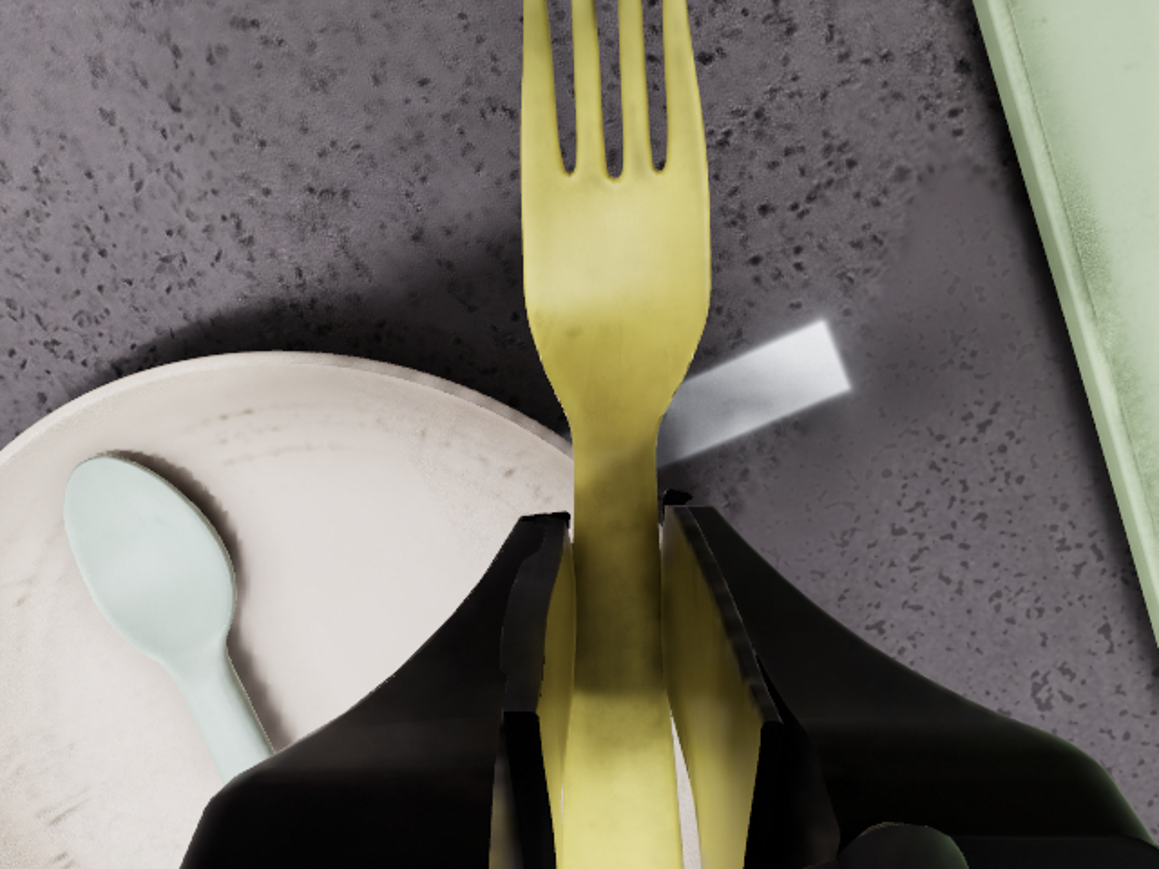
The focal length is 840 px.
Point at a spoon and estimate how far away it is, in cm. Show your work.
Position in the image: (158, 587)
Endpoints: (85, 461), (264, 730)
Size in the image = sqrt((264 - 85)^2 + (730 - 461)^2) = 323 px
Real size ≈ 7.6 cm
Distance from the camera = focal length * real size / size in the image = 840 * 7.6 / 323 = 19.8 cm
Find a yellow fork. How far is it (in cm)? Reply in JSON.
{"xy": [622, 811], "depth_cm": 12.9}
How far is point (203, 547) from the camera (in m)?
0.20
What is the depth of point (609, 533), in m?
0.11
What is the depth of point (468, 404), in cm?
17.1
